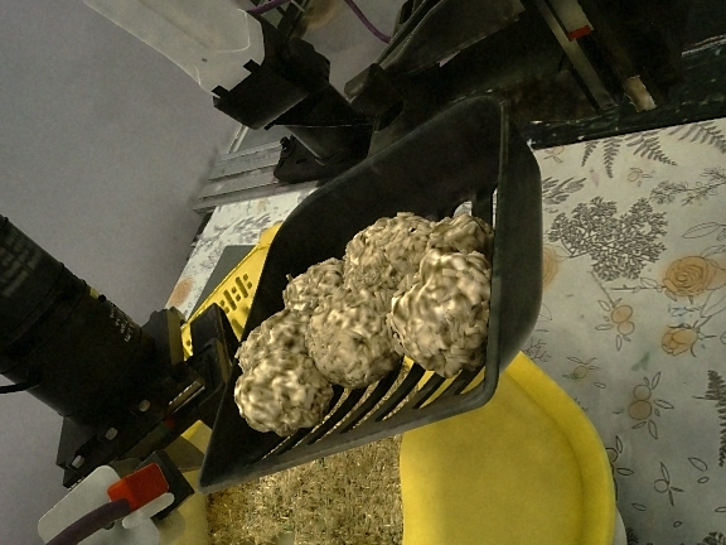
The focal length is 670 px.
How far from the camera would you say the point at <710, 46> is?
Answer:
450 millimeters.
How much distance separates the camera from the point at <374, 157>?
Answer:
That's 225 millimeters.
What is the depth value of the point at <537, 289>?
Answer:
Roughly 161 millimeters from the viewpoint.
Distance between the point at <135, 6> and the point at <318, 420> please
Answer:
Looks like 425 millimeters.
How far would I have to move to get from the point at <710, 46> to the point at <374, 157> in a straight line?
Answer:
It comes to 346 millimeters.
